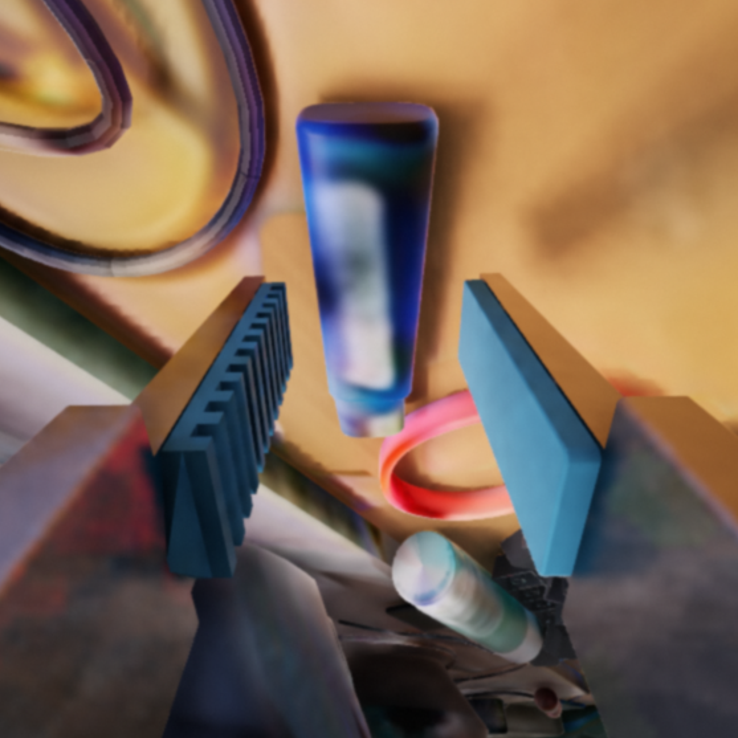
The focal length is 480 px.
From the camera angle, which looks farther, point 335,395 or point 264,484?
point 264,484

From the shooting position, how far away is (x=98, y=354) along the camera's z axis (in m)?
0.108

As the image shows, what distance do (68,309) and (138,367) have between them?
0.019 metres

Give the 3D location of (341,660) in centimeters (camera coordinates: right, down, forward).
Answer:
(-1.0, 10.9, 18.3)

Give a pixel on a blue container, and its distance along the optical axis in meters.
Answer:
[367,358], 0.101 meters

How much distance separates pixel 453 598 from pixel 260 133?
0.165m

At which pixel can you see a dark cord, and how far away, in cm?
(171, 259), 9.1 cm

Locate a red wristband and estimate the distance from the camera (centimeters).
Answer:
(437, 506), 16.2 centimeters

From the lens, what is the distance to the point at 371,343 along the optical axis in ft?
0.322

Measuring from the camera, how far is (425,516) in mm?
160

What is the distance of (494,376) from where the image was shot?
6.4 centimetres

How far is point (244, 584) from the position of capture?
0.524ft

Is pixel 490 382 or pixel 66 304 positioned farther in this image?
pixel 66 304

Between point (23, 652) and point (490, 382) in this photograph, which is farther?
point (490, 382)

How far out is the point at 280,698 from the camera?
0.148m

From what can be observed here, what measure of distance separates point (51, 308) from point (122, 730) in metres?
0.091

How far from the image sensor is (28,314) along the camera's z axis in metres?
0.097

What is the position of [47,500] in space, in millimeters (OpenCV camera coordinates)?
(-19, 8, 29)

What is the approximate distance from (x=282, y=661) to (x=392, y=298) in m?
0.128

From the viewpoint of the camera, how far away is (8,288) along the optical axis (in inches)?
3.74
